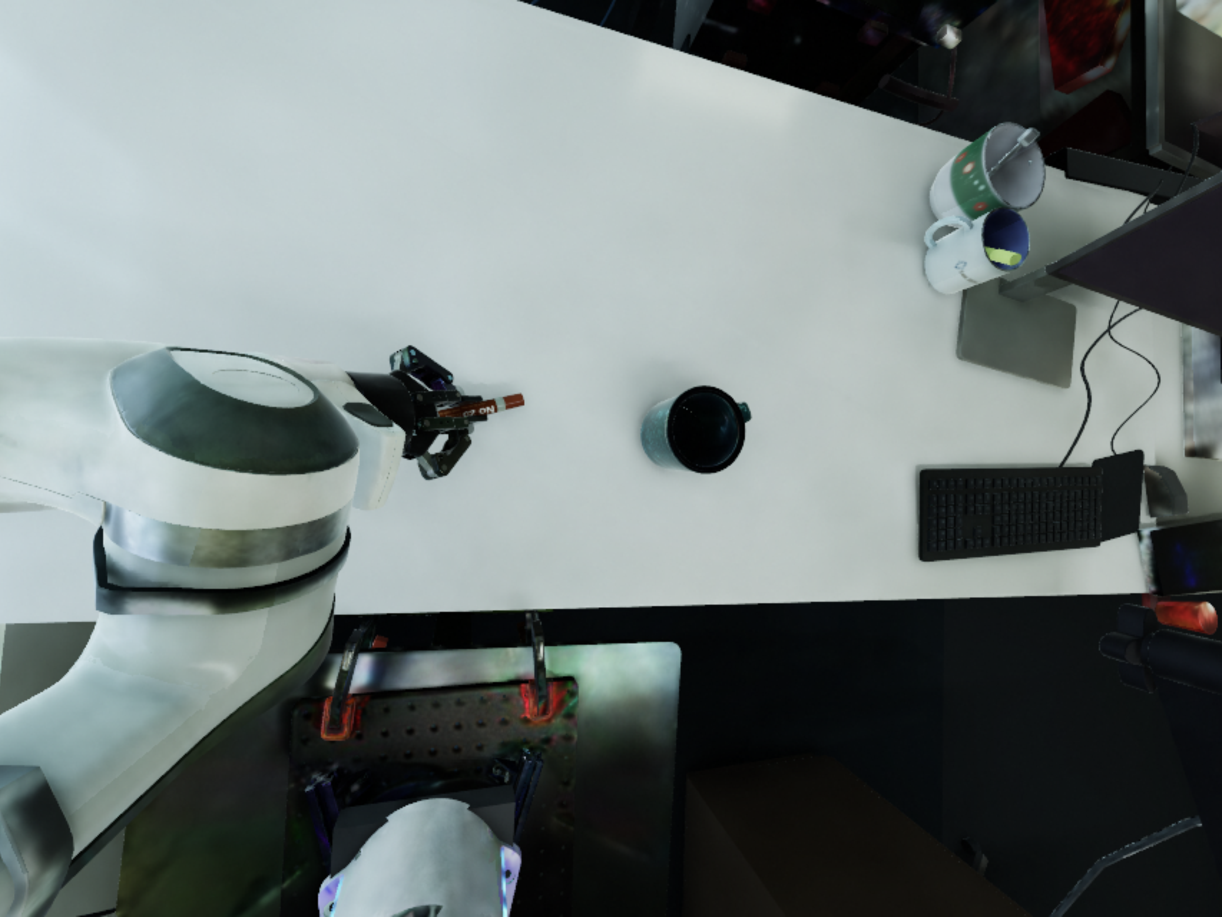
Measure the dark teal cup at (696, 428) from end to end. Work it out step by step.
True size ≈ 12.7 cm
Opposite edges: (643, 422), (744, 434)
Size in pixels = √((744 - 643)² + (434 - 422)²) = 102 px
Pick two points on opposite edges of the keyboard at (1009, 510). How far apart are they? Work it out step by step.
True size ≈ 15.0 cm
Opposite edges: (1009, 468), (1010, 554)
Size in pixels = √((1010 - 1009)² + (554 - 468)²) = 86 px
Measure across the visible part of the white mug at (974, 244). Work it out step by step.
True size ≈ 10.7 cm
Opposite edges: (964, 216), (987, 280)
Size in pixels = √((987 - 964)² + (280 - 216)²) = 68 px
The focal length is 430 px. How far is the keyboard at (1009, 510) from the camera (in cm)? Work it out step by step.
Depth = focal length · true size / size in pixels = 430 · 15.0 / 86 = 75.0 cm
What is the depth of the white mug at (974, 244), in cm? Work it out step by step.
Depth = focal length · true size / size in pixels = 430 · 10.7 / 68 = 67.7 cm
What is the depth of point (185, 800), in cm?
42.6
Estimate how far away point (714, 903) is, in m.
1.279
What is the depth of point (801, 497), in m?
0.658
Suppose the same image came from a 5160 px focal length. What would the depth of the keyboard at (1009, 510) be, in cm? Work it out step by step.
Depth = focal length · true size / size in pixels = 5160 · 15.0 / 86 = 900.0 cm
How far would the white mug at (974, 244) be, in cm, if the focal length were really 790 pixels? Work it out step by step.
Depth = focal length · true size / size in pixels = 790 · 10.7 / 68 = 124.3 cm
